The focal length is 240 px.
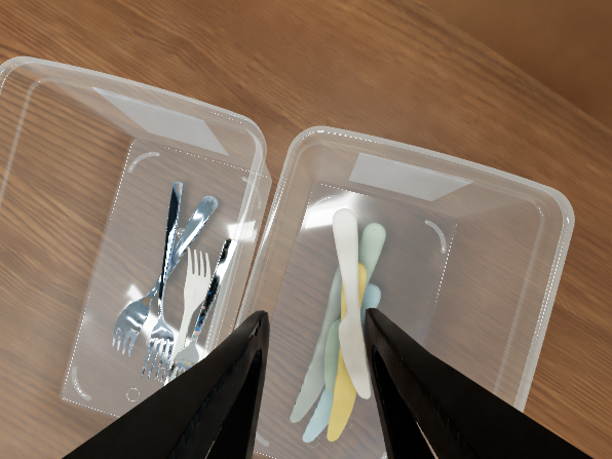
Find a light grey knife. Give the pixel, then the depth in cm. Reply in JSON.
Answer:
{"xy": [310, 394], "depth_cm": 23.4}

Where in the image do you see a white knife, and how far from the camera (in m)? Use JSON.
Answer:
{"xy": [346, 242], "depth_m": 0.211}

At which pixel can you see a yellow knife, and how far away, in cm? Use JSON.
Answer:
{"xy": [345, 402], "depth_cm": 21.9}

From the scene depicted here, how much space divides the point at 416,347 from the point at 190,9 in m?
0.363

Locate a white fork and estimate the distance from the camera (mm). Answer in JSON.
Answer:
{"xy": [194, 295], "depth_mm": 247}

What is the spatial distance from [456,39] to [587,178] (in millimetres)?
196

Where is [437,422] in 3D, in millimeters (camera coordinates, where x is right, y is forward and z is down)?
(23, 40, 33)

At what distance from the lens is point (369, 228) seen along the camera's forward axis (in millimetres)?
226

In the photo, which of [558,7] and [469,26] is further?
[469,26]

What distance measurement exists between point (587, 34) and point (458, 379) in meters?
0.313

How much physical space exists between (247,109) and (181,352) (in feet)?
0.850

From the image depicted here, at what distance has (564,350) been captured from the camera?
0.773 feet

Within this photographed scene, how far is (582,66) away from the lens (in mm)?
215

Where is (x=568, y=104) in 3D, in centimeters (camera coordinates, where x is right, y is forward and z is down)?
(26.9, 24.4, -12.7)

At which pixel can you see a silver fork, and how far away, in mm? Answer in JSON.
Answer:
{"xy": [131, 317], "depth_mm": 232}

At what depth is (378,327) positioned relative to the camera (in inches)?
2.88

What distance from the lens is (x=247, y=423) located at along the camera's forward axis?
0.069m

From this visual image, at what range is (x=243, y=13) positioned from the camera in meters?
0.259

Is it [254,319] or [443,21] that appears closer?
[254,319]

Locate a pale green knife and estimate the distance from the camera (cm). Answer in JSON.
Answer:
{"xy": [374, 231], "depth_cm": 22.5}

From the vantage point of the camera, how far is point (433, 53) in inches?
9.87

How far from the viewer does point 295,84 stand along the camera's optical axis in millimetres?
255

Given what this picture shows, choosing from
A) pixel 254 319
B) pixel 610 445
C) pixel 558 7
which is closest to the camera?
pixel 254 319
